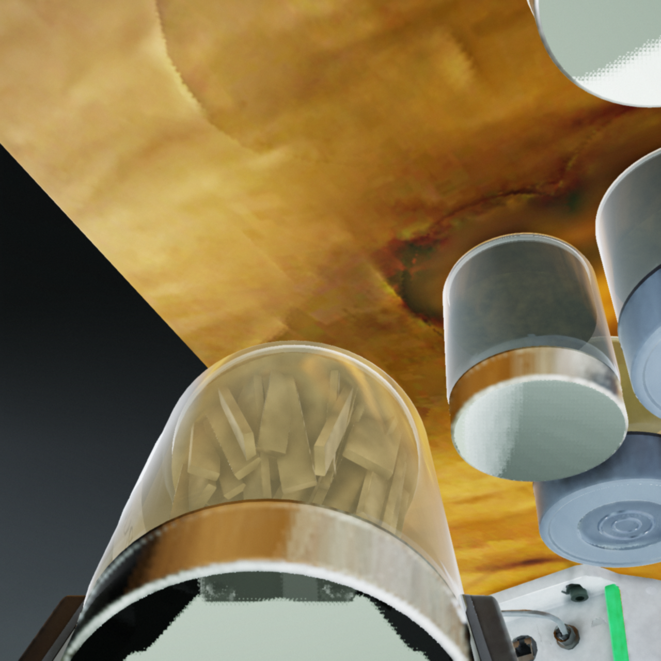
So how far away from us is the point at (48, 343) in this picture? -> 4.7 feet from the camera.
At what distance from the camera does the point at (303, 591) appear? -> Looks like 0.4 feet.
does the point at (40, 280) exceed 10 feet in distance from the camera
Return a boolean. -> false
